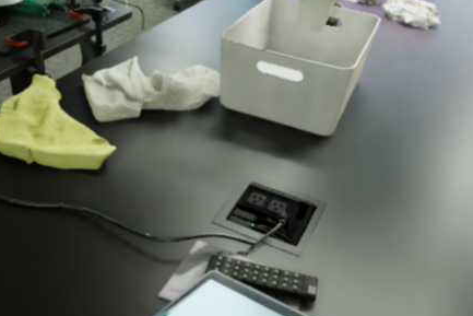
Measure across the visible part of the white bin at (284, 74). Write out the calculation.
True span ~ 31.3 cm
Edges: (220, 38), (359, 78)
Span in pixels = sqrt((359 - 220)**2 + (78 - 38)**2) = 145 px
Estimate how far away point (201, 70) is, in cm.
128.3
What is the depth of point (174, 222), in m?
0.88
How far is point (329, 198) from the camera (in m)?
0.98
